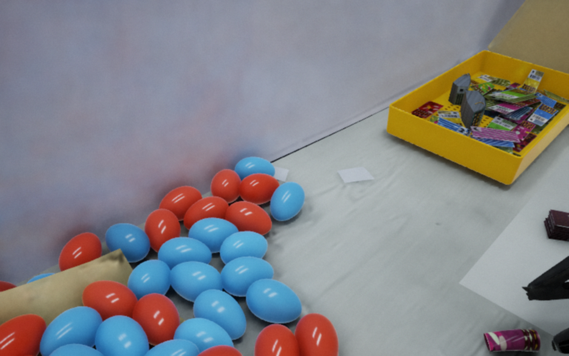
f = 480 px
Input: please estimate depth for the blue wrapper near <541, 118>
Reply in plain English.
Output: I'd say 56.1 centimeters.
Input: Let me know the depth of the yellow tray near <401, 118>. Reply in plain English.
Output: Looks like 51.3 centimeters.
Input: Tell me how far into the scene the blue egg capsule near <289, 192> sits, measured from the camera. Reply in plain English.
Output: Somewhere near 41.1 centimeters.
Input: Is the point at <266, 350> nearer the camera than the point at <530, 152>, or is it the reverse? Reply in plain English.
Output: I'd say the point at <266, 350>.
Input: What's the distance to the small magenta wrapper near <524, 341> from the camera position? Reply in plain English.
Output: The camera is 31.4 centimeters from the small magenta wrapper near <524, 341>.
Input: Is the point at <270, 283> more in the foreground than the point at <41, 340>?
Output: nope
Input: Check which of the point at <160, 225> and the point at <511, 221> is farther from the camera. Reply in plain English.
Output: The point at <511, 221> is further away.
